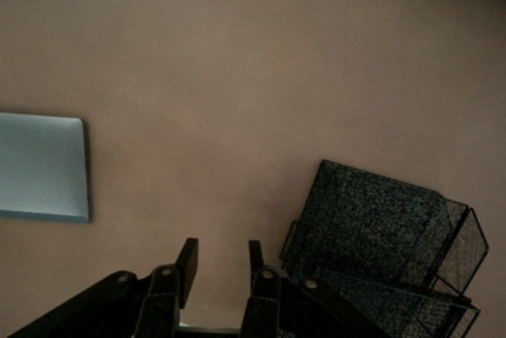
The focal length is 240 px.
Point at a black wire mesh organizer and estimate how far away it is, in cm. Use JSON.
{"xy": [427, 296], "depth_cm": 35.5}
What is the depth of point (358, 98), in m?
0.446
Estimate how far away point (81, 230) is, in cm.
52.0
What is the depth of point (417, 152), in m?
0.466
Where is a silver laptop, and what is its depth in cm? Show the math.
Position in the image: (27, 167)
Endpoints: (6, 217), (14, 113)
Size in pixels = √((14 - 6)² + (217 - 113)²) = 104 px
Actual size ≈ 21.4 cm
Depth = focal length · actual size / size in pixels = 240 · 21.4 / 104 = 49.4 cm
